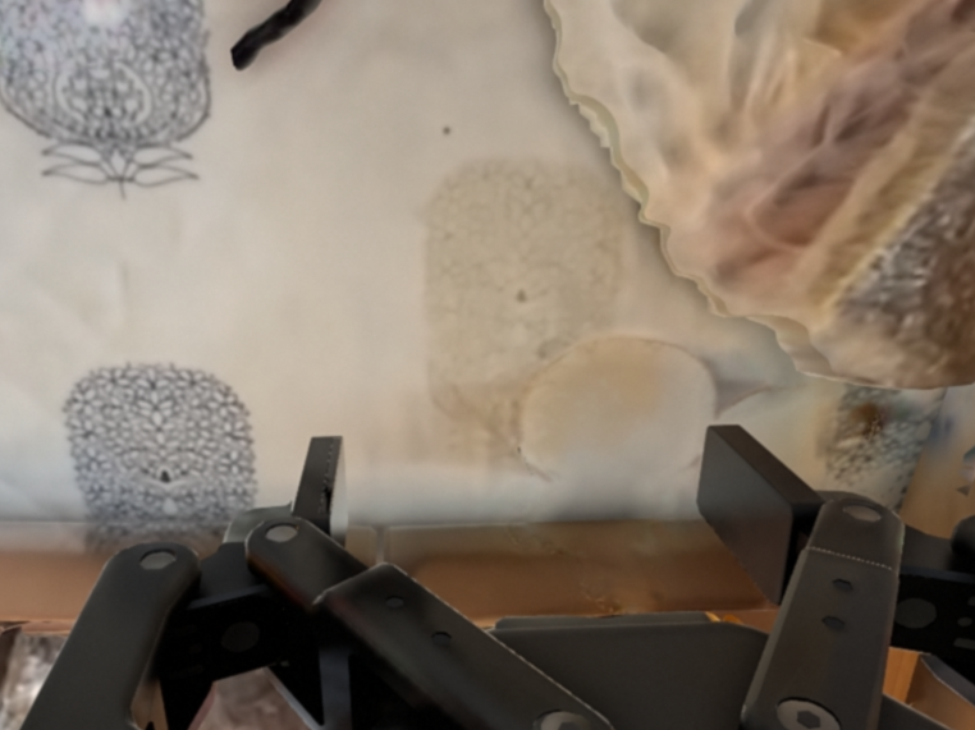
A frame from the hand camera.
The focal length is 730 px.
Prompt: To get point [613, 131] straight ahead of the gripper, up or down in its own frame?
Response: up

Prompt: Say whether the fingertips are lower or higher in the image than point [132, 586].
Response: higher

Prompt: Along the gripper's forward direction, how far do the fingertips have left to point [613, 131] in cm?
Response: 12.0 centimeters

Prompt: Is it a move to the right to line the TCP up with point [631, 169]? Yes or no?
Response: yes

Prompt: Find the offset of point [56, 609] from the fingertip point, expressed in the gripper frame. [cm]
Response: 16.8 centimeters left, 11.5 centimeters down and 9.1 centimeters forward

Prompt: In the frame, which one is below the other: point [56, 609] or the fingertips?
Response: point [56, 609]

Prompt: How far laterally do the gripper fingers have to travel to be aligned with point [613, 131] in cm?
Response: 5.1 centimeters right

